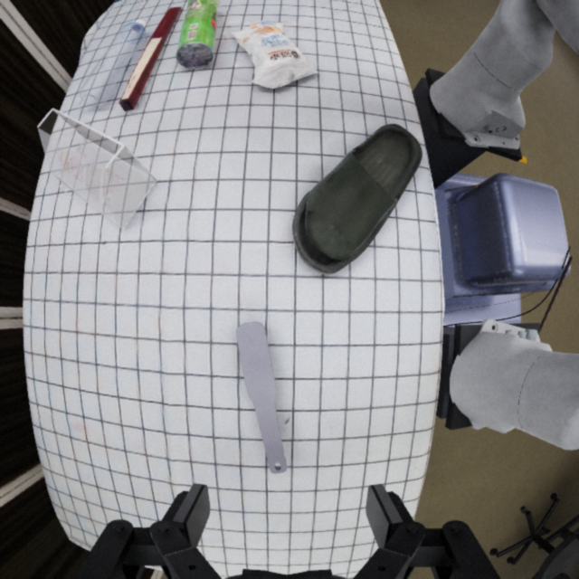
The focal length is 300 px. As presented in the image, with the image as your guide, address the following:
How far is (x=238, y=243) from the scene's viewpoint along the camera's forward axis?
404 millimetres

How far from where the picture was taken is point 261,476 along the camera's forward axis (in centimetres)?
38.4

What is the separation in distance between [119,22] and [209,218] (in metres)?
0.625

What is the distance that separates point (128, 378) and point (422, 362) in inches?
17.42

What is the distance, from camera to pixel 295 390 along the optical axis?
396 millimetres

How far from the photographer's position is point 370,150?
41.1 cm

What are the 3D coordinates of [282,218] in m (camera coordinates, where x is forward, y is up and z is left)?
(0.410, 0.100, 0.010)

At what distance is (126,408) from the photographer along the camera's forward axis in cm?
37.9

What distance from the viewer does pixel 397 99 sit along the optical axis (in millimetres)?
436

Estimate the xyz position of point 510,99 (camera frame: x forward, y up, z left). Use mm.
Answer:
(315, 311, -361)

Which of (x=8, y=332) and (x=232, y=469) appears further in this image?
(x=8, y=332)

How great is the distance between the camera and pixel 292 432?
0.391m

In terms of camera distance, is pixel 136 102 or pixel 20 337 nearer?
pixel 136 102

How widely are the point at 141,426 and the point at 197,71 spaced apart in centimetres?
61.2

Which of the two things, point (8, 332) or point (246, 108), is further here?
point (8, 332)

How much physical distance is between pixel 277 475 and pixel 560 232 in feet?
2.251

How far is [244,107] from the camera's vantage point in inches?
16.48
